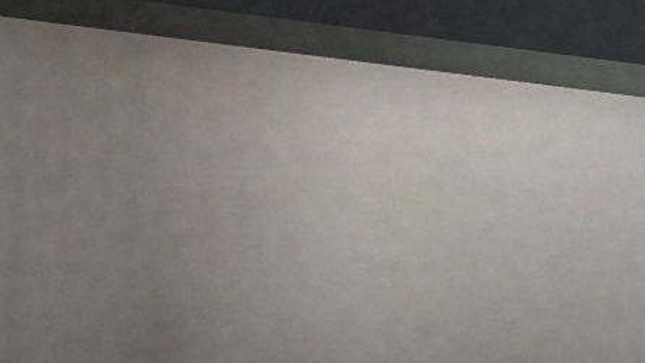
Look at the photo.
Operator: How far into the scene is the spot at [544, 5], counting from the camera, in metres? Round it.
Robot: 0.08 meters.
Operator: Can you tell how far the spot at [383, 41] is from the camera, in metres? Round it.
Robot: 0.08 meters.
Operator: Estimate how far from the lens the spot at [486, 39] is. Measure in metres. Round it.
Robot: 0.08 meters.
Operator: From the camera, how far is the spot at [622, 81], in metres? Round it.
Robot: 0.08 meters.
